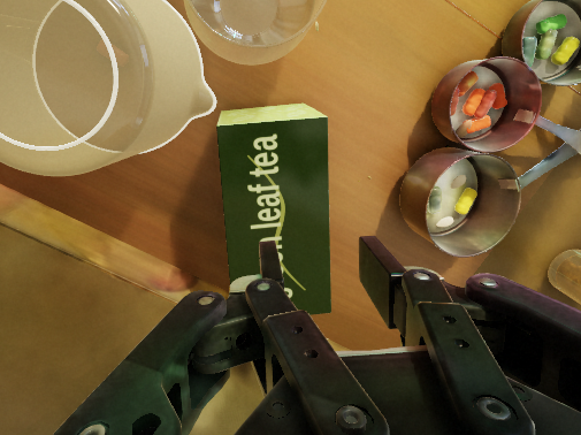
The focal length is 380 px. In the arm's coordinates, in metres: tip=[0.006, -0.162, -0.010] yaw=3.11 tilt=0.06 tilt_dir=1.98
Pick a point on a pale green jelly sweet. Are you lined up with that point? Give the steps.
Pale green jelly sweet: pixel (549, 37)
Going straight down, the gripper lands at: (293, 203)
Offset right in the image ≈ 0.212 m
Offset up in the image ≈ 0.098 m
Image right, in the arm's axes = (cos(yaw), sin(yaw)) = (cos(3.11), sin(3.11)) = (-1.000, 0.032)
Image up, in the arm's axes = (-sin(yaw), cos(yaw)) = (-0.032, -1.000)
Move = offset right × image right + offset up × image up = 0.212 × (-1.000, 0.032) + 0.098 × (-0.032, -1.000) = (-0.215, -0.091) m
Goal = tip + move = (0.006, -0.162) + (-0.215, -0.091) = (-0.209, -0.253) m
Distance to move = √((-0.215)² + (-0.091)²) = 0.233 m
Lined up (within 0.02 m)? 0.233 ≥ 0.02, so no
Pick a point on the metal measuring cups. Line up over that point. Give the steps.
Metal measuring cups: pixel (492, 199)
Going straight down, the gripper lands at: (293, 203)
Offset right in the image ≈ 0.181 m
Offset up in the image ≈ -0.032 m
Image right, in the arm's axes = (cos(yaw), sin(yaw)) = (cos(3.11), sin(3.11)) = (-1.000, 0.032)
Image up, in the arm's axes = (-sin(yaw), cos(yaw)) = (-0.032, -1.000)
Move = offset right × image right + offset up × image up = 0.181 × (-1.000, 0.032) + (-0.032) × (-0.032, -1.000) = (-0.180, 0.038) m
Goal = tip + move = (0.006, -0.162) + (-0.180, 0.038) = (-0.174, -0.124) m
Distance to move = √((-0.180)² + 0.038²) = 0.184 m
Lined up already (within 0.02 m)? 0.184 ≥ 0.02, so no
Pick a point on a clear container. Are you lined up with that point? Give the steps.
Clear container: pixel (68, 40)
Going straight down, the gripper lands at: (293, 203)
Offset right in the image ≈ -0.106 m
Offset up in the image ≈ 0.099 m
Image right, in the arm's axes = (cos(yaw), sin(yaw)) = (cos(3.11), sin(3.11)) = (-1.000, 0.032)
Image up, in the arm's axes = (-sin(yaw), cos(yaw)) = (-0.032, -1.000)
Move = offset right × image right + offset up × image up = -0.106 × (-1.000, 0.032) + 0.099 × (-0.032, -1.000) = (0.103, -0.102) m
Goal = tip + move = (0.006, -0.162) + (0.103, -0.102) = (0.109, -0.264) m
Distance to move = √(0.103² + (-0.102)²) = 0.145 m
Lined up (within 0.02 m)? 0.145 ≥ 0.02, so no
